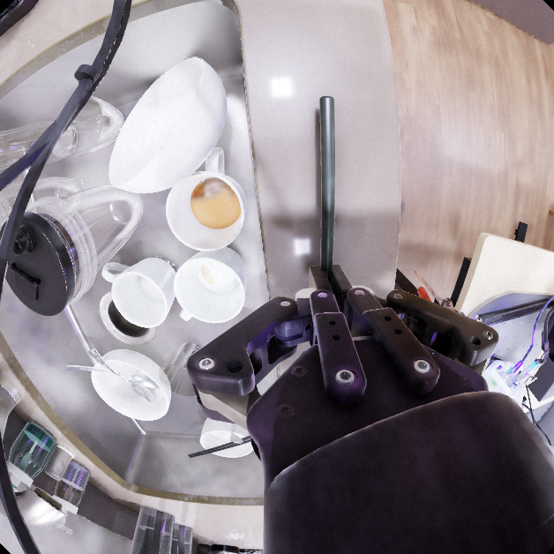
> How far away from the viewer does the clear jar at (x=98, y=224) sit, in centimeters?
Around 20.6 centimeters.
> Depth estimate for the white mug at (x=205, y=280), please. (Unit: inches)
That's 14.8 inches.
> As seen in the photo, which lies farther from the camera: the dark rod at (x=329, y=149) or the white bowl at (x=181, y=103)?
The white bowl is farther.
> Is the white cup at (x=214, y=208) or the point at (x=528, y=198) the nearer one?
The closer one is the white cup at (x=214, y=208).
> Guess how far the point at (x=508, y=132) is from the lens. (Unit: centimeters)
Depth: 86.7 centimeters.
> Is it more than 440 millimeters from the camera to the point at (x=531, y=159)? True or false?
true
